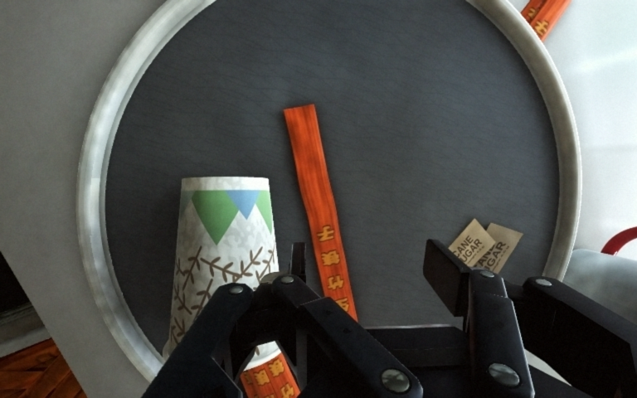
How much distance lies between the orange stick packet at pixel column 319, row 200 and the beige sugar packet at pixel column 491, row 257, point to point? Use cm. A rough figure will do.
19

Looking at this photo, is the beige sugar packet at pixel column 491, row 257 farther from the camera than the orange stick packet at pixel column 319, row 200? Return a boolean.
True

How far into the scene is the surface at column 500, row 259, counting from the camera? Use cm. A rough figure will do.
31

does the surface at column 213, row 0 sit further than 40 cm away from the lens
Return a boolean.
False

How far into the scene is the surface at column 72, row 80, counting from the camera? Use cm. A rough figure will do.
24

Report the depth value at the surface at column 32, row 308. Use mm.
385

